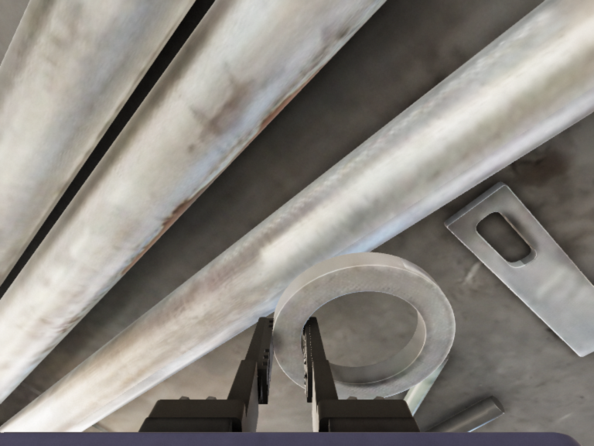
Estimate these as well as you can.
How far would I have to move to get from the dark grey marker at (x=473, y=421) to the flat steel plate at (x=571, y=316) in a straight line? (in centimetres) I get 12.6 cm.
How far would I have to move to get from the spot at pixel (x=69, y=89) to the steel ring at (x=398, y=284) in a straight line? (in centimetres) I get 18.1 cm.
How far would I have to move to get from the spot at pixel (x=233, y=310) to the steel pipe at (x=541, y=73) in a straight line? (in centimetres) I get 19.3 cm.
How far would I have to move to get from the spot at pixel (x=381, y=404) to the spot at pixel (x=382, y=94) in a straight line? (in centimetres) I get 16.1 cm.
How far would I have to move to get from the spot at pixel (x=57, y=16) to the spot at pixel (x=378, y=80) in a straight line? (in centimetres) I get 15.8 cm.
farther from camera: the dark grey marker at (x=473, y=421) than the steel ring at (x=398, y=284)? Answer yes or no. Yes.
